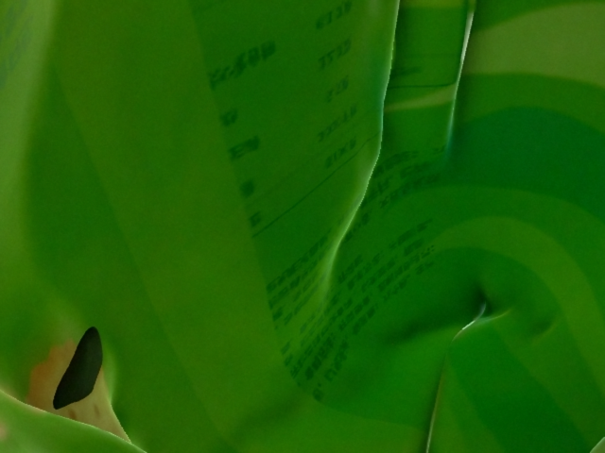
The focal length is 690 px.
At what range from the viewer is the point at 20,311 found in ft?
0.223

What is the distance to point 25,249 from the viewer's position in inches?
2.68

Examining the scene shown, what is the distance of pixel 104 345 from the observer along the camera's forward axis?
8.8 centimetres

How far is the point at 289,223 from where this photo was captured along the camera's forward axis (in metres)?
0.108

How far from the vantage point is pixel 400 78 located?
4.83 inches

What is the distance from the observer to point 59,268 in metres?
0.075

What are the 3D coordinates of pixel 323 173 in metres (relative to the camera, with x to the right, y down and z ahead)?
(0.003, -0.008, 0.108)

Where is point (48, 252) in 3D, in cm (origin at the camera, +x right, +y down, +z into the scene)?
(-2.7, 0.3, 7.3)

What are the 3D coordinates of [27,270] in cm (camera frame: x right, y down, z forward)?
(-2.8, 0.4, 6.9)

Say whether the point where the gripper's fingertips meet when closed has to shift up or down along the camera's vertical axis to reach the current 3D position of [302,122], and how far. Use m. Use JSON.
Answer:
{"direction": "up", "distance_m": 0.036}

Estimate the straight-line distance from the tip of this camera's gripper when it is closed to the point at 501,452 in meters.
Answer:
0.041

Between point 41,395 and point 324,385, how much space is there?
0.255ft

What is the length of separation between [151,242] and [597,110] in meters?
0.084

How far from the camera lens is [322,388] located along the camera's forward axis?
138 mm

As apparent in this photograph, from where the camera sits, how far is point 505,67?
12.9 centimetres

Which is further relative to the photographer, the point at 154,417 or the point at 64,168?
the point at 154,417

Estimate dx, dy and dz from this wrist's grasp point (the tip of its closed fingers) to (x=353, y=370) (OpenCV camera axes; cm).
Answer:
(-0.5, 0.9, 5.1)

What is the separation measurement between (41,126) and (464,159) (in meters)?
0.096

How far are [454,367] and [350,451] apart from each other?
0.033 meters

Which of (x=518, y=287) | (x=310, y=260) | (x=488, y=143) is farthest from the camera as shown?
(x=518, y=287)

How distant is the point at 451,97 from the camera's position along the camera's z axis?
0.409 feet

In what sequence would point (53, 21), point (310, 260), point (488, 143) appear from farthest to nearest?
1. point (488, 143)
2. point (310, 260)
3. point (53, 21)

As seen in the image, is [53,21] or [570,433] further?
[570,433]

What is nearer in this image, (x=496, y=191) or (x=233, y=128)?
(x=233, y=128)

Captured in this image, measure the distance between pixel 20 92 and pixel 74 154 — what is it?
13 millimetres

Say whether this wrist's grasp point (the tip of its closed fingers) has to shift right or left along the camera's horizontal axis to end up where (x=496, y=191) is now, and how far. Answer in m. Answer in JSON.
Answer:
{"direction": "right", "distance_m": 0.025}

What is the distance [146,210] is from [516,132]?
0.266 feet
